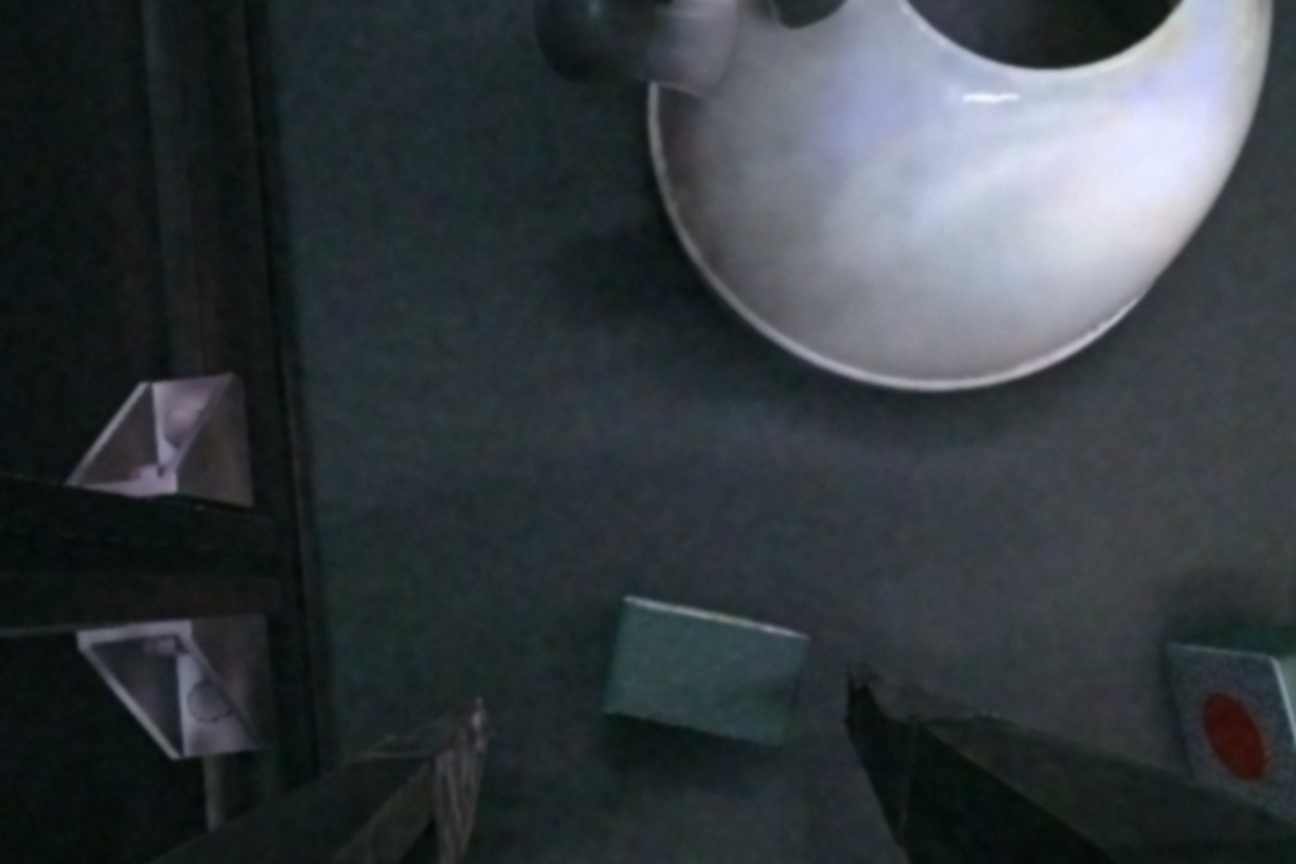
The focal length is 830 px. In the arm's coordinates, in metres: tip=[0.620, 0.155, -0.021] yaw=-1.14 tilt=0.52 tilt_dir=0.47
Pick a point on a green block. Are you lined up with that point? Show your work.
Green block: pixel (737, 661)
Where the gripper would land: (668, 689)
Offset right in the picture ≈ 0.013 m
Offset up in the picture ≈ 0.005 m
Picture right, in the arm's axes = (cos(yaw), sin(yaw)) = (cos(-1.14), sin(-1.14)) = (0.418, -0.909)
Picture up, in the arm's axes = (-sin(yaw), cos(yaw)) = (0.909, 0.418)
Move = offset right · picture right + offset up · picture up = 0.013 · (0.418, -0.909) + 0.005 · (0.909, 0.418) = (0.010, -0.010) m
Goal = tip + move = (0.620, 0.155) + (0.010, -0.010) = (0.630, 0.145) m
Length of the move = √(0.010² + (-0.010)²) = 0.014 m
Lined up (within 0.02 m)? 0.014 < 0.02, so yes
